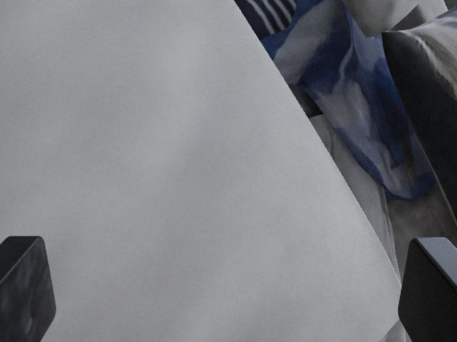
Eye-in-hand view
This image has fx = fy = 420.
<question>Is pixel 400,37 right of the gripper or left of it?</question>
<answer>Relative to my fingers, pixel 400,37 is on my right.</answer>
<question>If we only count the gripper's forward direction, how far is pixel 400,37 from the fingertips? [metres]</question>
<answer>In the pointing direction, the distance still to close between the jaws and pixel 400,37 is 0.358 metres.</answer>
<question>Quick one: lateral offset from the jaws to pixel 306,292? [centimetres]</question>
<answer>The left/right gap between the gripper fingers and pixel 306,292 measures 6.0 centimetres to the right.</answer>
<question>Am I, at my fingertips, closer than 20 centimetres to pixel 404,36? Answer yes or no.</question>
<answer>No</answer>
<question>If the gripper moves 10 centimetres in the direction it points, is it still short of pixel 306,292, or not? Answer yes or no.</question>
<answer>Yes</answer>
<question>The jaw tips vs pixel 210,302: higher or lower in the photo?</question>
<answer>The jaw tips are higher in the photo.</answer>
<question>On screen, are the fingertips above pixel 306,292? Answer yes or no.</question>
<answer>Yes.</answer>
